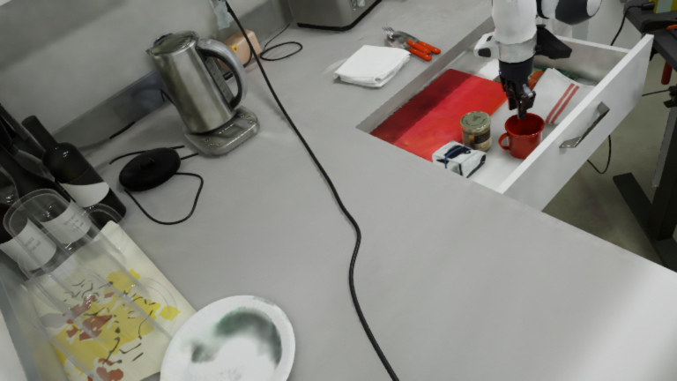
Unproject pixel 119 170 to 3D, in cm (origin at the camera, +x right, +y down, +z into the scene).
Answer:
(-59.9, -5.4, 132.4)

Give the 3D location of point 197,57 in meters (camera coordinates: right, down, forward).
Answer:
(-0.342, -0.323, 1.178)

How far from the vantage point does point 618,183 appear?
1912 millimetres

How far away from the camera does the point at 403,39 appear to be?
1.379 metres

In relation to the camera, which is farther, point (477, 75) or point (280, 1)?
point (280, 1)

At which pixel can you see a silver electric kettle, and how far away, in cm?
(182, 64), 116.2 cm

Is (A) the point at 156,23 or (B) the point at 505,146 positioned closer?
(B) the point at 505,146

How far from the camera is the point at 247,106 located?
1384 mm

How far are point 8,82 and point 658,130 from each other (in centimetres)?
243.1

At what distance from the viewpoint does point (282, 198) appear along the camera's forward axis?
1069 millimetres

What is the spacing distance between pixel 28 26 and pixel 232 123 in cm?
56.1

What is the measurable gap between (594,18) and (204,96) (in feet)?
5.151

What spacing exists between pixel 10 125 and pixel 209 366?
2.651 feet

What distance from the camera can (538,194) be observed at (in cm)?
109.7

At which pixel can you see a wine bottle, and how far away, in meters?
(70, 162), 1.033 meters

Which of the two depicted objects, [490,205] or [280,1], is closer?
[490,205]

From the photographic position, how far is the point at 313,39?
1.569 metres

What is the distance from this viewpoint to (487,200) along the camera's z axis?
914 millimetres

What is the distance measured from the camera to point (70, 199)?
43.35 inches
